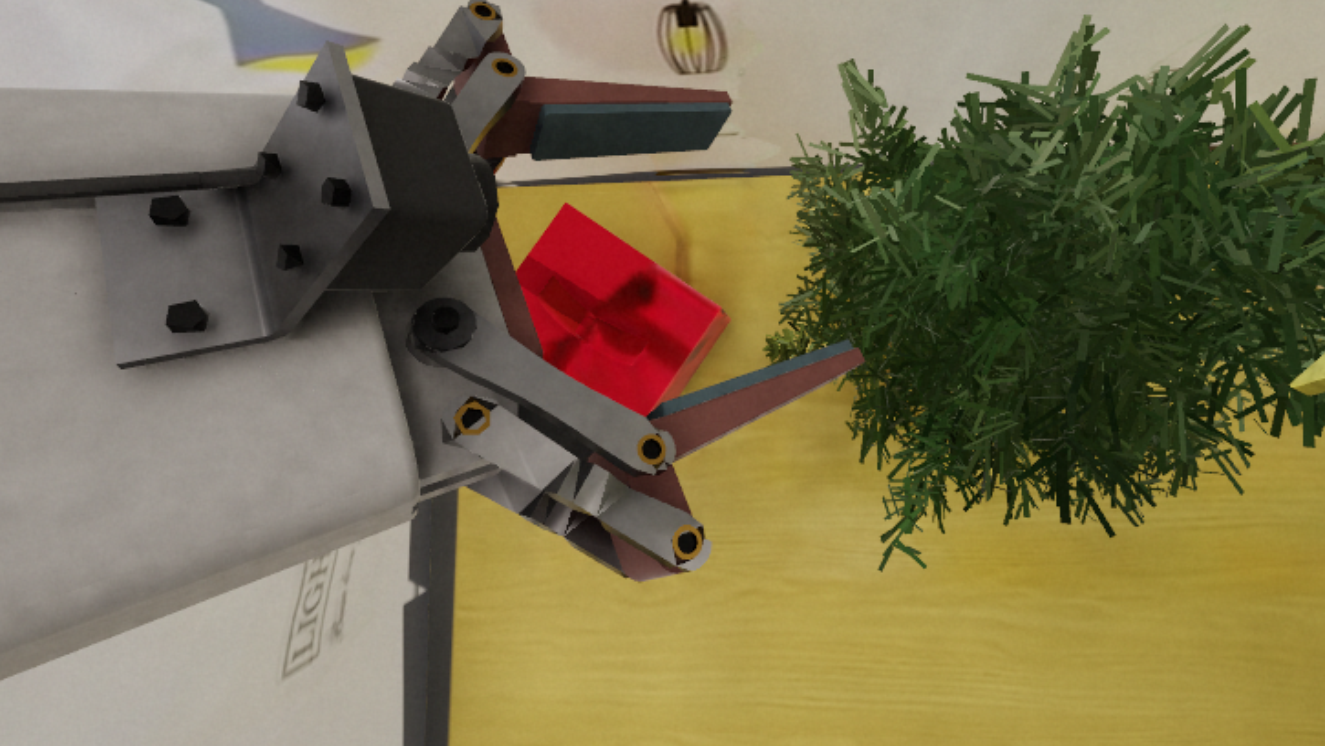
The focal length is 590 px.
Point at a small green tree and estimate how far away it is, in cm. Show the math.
Location: (1035, 309)
Endpoints: (1064, 49), (1149, 504)
Size in the image = √((1149 − 1064)² + (504 − 49)²) = 463 px
Real size ≈ 19.1 cm
Depth = focal length × real size / size in the image = 590 × 19.1 / 463 = 24.3 cm
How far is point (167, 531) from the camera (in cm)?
7.6
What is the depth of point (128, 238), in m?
0.085
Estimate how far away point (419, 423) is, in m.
0.103
